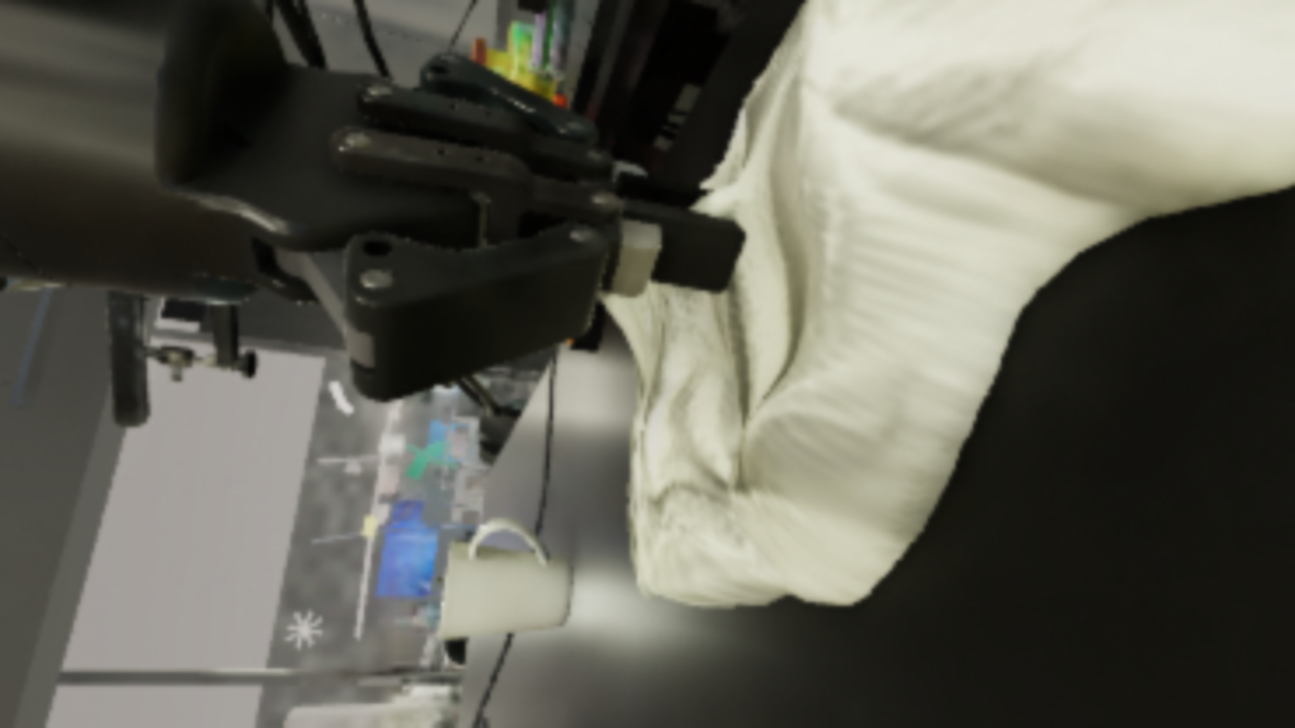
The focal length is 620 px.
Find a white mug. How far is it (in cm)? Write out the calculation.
Pixel: (477, 579)
Edges: (445, 579), (573, 579)
Size in the image = 573 − 445 = 128 px
True size ≈ 10.9 cm
Distance = focal length × true size ÷ size in the image = 620 × 10.9 ÷ 128 = 52.8 cm
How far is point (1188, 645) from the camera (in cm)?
9.1
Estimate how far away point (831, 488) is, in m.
0.14
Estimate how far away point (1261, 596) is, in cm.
8.3
